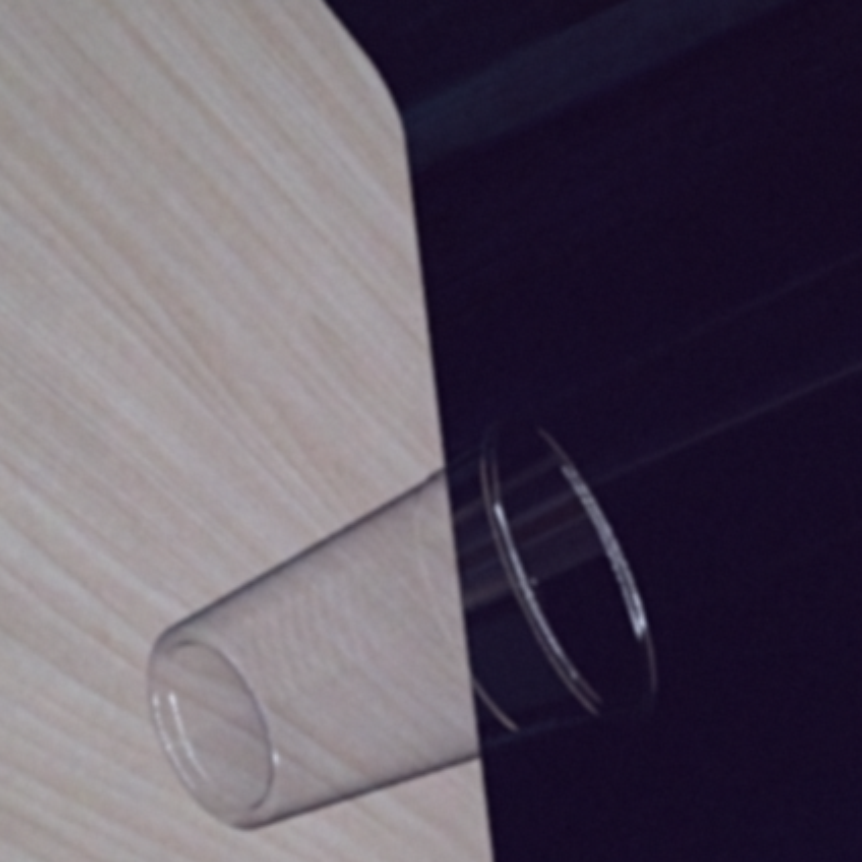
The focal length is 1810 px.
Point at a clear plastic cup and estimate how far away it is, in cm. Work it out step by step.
Position in the image: (320, 710)
Edge pixels: (146, 684), (624, 557)
Size in pixels = sqrt((624 - 146)^2 + (684 - 557)^2) = 495 px
Physical size: about 10.8 cm
Depth = focal length * physical size / size in pixels = 1810 * 10.8 / 495 = 39.5 cm
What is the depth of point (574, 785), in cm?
166.9
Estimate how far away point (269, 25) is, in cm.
62.2
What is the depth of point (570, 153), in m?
1.73
